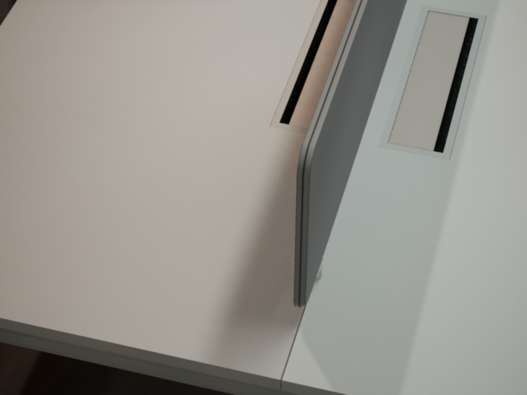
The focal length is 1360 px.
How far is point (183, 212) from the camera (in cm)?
215.2
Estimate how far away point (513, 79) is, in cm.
237.4
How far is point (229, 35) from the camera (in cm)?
246.1
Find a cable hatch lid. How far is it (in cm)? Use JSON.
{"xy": [438, 40], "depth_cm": 245.2}
